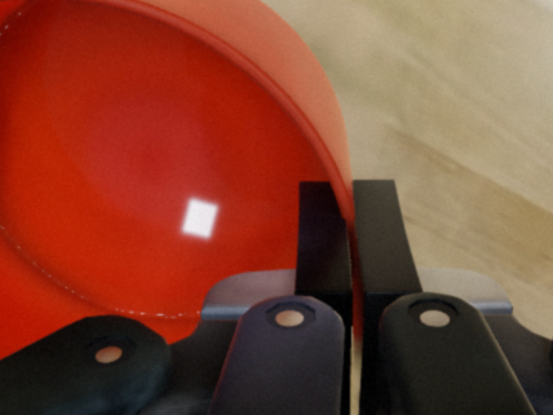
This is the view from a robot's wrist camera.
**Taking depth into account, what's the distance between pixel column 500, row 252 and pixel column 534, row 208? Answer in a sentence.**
It comes to 0.8 in.

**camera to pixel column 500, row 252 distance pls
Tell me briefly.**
About 9.3 in.

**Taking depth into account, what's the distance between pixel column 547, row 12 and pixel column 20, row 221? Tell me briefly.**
Somewhere around 6.1 in.

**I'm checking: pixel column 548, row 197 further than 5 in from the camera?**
yes

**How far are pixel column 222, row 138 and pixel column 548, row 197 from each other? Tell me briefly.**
Approximately 5.0 in.

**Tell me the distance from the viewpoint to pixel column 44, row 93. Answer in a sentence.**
It's 5.9 in away.

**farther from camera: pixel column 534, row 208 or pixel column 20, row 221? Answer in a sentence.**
Pixel column 534, row 208 is further.

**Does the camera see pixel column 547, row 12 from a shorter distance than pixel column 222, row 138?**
no

